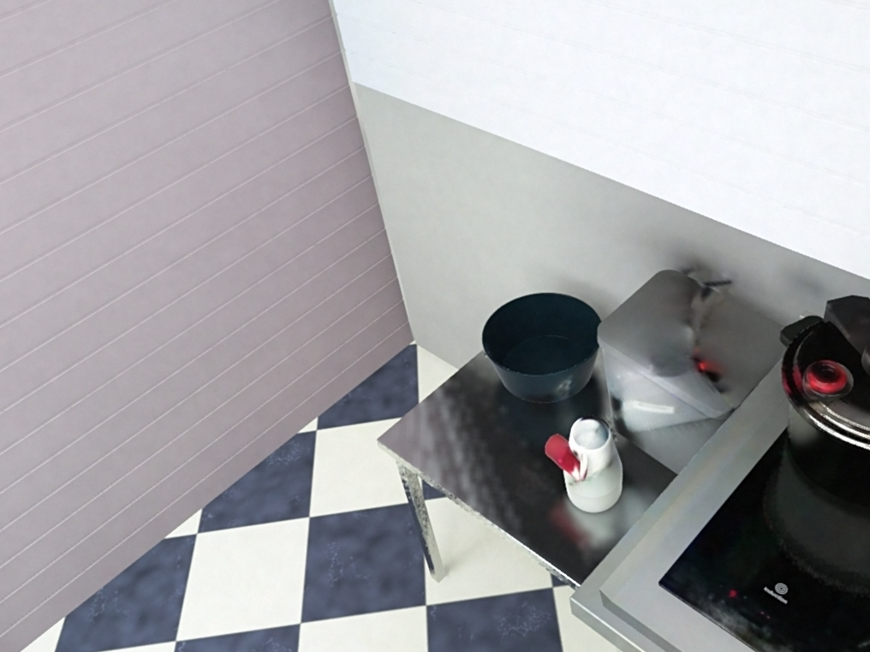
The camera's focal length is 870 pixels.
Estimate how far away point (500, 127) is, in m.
2.035
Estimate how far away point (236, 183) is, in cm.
228.5
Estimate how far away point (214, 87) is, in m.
2.131
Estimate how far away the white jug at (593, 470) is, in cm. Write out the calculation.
Actual size ≈ 18.3 cm
Edges: (571, 428), (612, 505)
Apparent size = √((612 − 571)² + (505 − 428)²) = 87 px
Depth = focal length × actual size ÷ apparent size = 870 × 18.3 ÷ 87 = 183.0 cm
